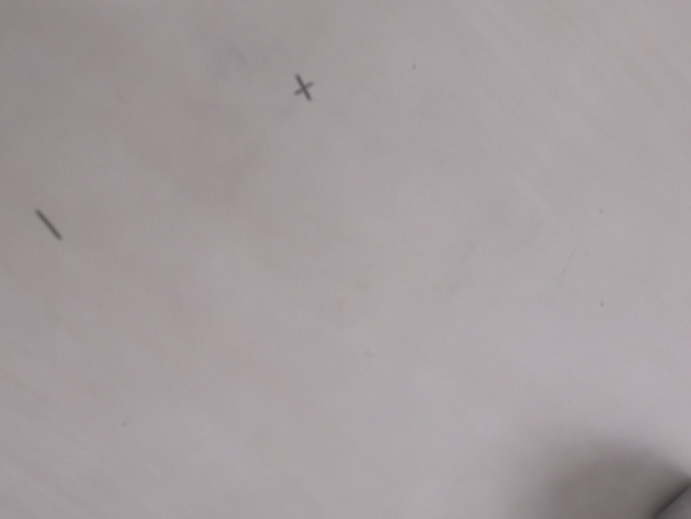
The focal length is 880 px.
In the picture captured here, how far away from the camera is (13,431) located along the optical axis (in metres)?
0.344

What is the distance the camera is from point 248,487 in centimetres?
37.1

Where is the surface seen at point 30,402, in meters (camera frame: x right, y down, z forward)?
(-0.124, 0.056, 0.342)

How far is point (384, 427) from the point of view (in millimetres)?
376

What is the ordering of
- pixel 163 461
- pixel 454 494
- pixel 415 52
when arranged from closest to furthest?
1. pixel 415 52
2. pixel 163 461
3. pixel 454 494

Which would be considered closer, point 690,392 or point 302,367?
point 302,367

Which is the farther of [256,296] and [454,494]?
[454,494]

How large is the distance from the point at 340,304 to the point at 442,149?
0.074 meters

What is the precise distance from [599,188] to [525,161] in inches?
1.39

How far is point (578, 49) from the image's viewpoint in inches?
13.55

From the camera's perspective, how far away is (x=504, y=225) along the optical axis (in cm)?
35.9

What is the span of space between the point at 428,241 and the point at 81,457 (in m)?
0.165

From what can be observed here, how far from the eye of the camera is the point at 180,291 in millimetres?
341

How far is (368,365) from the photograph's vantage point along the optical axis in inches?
14.40

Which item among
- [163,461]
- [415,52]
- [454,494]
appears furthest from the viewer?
[454,494]

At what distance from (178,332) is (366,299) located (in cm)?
7.7

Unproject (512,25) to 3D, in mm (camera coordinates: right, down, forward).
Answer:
(64, -90, 336)

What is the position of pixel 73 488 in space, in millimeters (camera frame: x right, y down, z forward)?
(-111, 93, 356)

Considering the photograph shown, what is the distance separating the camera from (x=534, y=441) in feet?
1.287

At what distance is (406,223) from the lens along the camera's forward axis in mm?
351

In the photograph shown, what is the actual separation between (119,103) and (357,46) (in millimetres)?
90

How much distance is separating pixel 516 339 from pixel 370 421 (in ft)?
0.235
